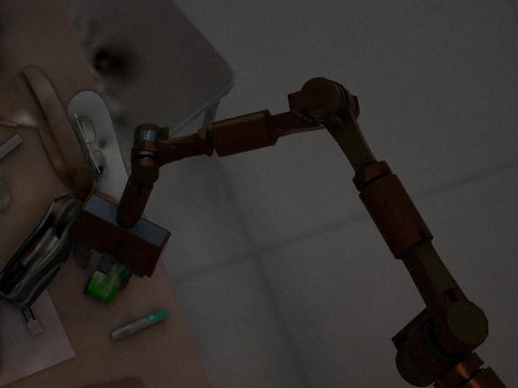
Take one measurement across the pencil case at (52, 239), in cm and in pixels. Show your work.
Actual size ≈ 21.5 cm
Opposite edges: (8, 301), (80, 201)
Size in the image = √((80 - 8)² + (301 - 201)²) = 123 px
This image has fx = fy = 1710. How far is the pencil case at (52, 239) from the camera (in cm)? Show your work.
Distance from the camera = focal length × actual size / size in the image = 1710 × 21.5 / 123 = 298.9 cm
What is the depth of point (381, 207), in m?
2.580
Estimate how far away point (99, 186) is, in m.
3.081
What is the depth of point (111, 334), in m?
2.997
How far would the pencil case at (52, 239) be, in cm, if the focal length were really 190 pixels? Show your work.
Distance from the camera = focal length × actual size / size in the image = 190 × 21.5 / 123 = 33.2 cm
